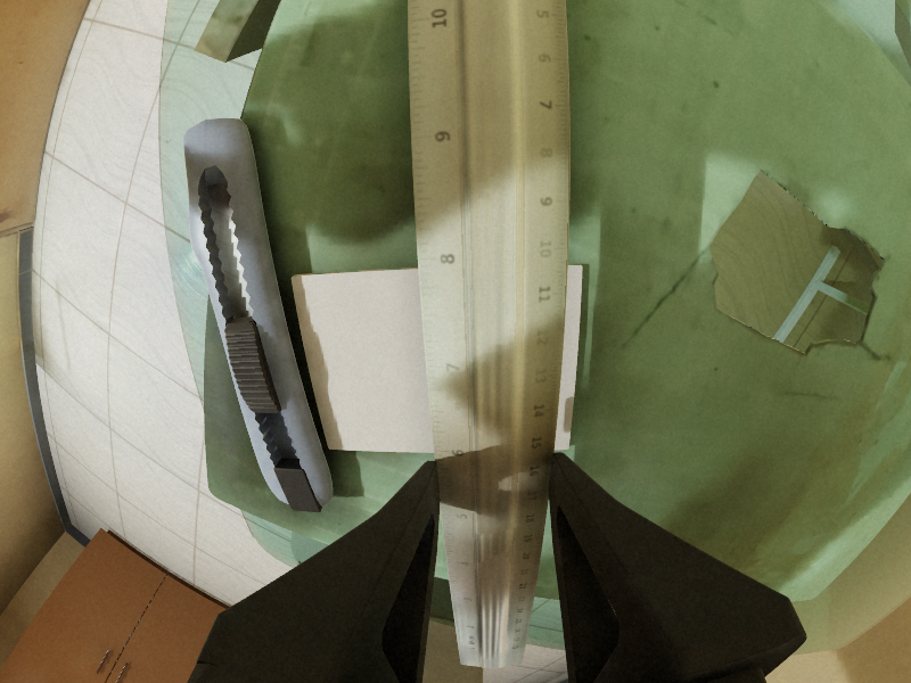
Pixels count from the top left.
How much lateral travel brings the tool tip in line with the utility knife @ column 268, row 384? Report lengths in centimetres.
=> Left 7.2 cm
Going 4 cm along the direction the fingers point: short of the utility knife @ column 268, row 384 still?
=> No
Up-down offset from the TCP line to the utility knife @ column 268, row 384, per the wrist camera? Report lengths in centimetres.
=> Up 1.7 cm
